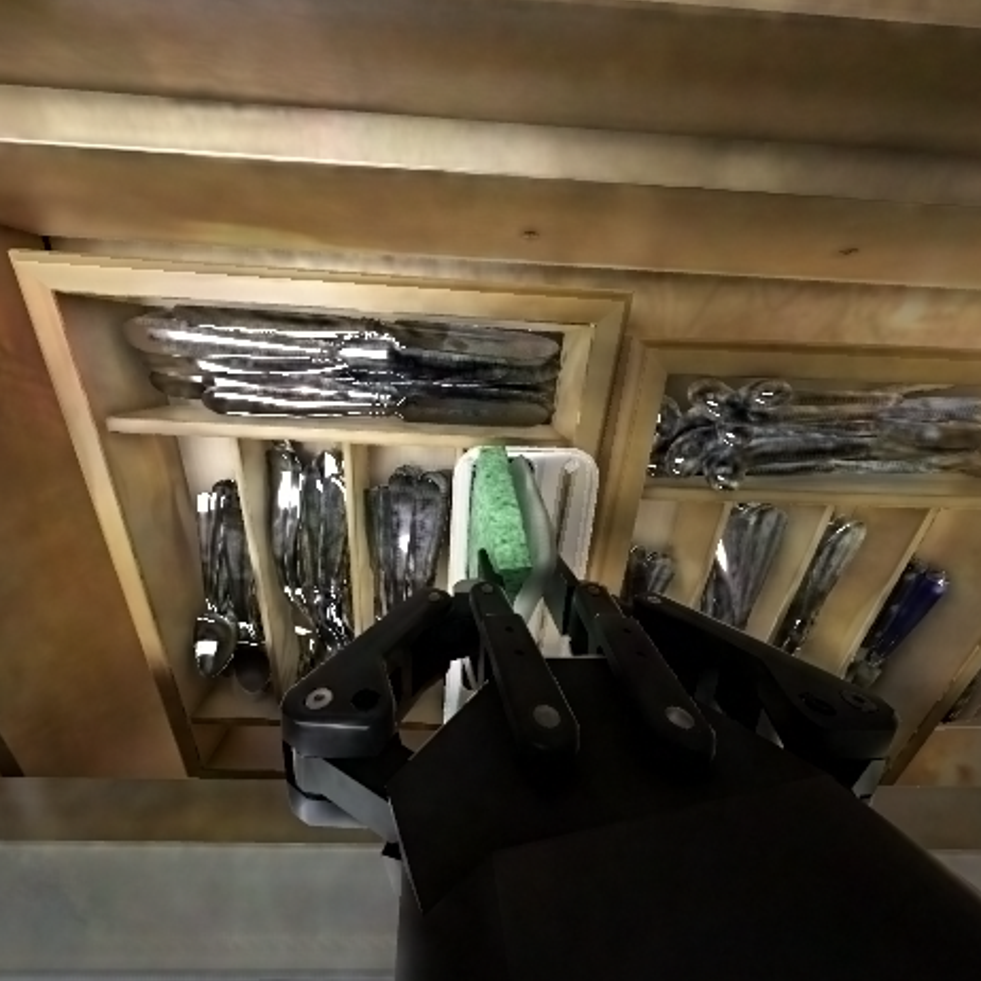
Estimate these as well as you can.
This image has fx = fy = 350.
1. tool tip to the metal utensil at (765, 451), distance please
Approximately 16.6 centimeters.
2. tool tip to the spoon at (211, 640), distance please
Approximately 25.8 centimeters.
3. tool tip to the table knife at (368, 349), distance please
Approximately 14.9 centimeters.
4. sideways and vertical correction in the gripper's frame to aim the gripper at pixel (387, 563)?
7.9 centimeters to the left, 3.7 centimeters down.
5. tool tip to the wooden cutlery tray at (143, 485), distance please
Approximately 23.8 centimeters.
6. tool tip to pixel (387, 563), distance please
Approximately 12.4 centimeters.
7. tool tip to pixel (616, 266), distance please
Approximately 19.6 centimeters.
